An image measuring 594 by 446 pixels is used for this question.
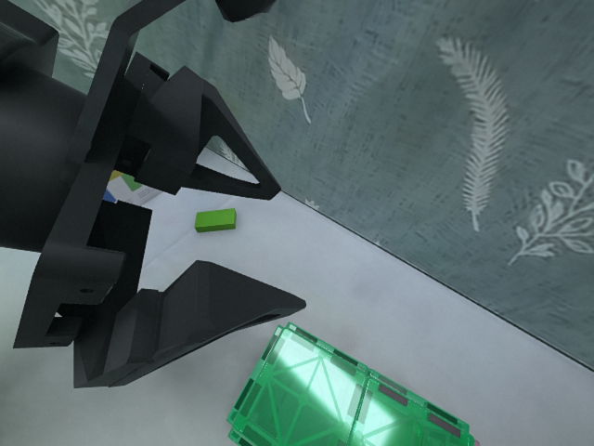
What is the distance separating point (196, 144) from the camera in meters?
0.090

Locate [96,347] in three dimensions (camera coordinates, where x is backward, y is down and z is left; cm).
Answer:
(-7.8, 4.1, 6.6)

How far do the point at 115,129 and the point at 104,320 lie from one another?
65mm

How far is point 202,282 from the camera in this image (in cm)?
6.2

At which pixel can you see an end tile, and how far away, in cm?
(248, 385), 18.0 cm

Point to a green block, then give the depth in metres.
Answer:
[204,219], 0.357 metres

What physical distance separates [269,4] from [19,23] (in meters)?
0.080

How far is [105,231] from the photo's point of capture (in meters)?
0.096

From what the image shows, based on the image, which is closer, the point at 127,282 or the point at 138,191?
the point at 127,282

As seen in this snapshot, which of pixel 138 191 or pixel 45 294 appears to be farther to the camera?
pixel 138 191

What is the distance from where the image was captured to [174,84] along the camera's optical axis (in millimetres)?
108

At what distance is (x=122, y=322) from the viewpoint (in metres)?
0.076

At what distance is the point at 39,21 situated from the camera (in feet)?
0.251

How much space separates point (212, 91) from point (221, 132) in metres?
0.020

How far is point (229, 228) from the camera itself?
0.361m

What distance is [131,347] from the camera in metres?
0.062

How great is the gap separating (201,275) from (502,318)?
37.2 centimetres

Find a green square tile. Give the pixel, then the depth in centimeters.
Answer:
[438, 413], 17.1 centimeters

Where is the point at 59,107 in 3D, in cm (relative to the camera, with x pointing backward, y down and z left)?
(-6.6, -3.2, 6.6)

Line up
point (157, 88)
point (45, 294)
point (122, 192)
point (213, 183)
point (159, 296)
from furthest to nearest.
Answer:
point (122, 192)
point (213, 183)
point (157, 88)
point (159, 296)
point (45, 294)
